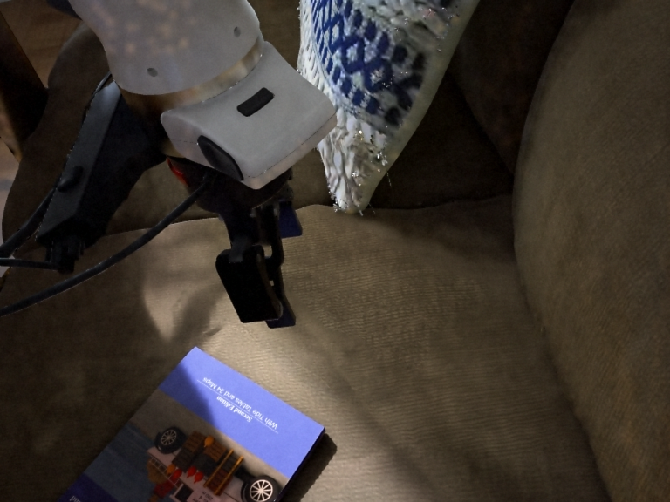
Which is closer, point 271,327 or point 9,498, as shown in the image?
point 271,327

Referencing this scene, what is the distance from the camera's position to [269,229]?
1.463 ft

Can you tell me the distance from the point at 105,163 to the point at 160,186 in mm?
426

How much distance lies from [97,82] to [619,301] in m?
0.763

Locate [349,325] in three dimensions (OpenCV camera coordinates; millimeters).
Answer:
(14, 73, 626)

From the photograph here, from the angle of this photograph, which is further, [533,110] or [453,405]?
[533,110]

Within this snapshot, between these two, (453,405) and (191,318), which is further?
(191,318)

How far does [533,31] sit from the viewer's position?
23.48 inches

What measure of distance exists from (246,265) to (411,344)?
9.88 inches

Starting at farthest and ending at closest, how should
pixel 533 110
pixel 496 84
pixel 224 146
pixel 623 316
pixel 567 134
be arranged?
pixel 496 84 > pixel 533 110 > pixel 567 134 > pixel 623 316 > pixel 224 146

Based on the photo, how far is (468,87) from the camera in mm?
765

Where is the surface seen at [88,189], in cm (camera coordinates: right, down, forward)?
(-14.2, -3.5, 37.1)

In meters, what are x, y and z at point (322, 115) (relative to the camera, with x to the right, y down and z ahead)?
(-0.007, -0.073, 0.344)

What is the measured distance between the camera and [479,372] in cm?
58.0

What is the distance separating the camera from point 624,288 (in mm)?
448

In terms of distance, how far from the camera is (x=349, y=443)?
556 millimetres

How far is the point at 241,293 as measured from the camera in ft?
1.382

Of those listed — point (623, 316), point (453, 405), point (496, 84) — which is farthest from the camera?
point (496, 84)

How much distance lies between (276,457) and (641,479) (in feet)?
0.919

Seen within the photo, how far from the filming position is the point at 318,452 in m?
0.554

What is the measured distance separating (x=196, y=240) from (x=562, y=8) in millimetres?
441

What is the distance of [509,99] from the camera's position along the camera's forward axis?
0.645 metres

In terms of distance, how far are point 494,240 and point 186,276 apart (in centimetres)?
33.0
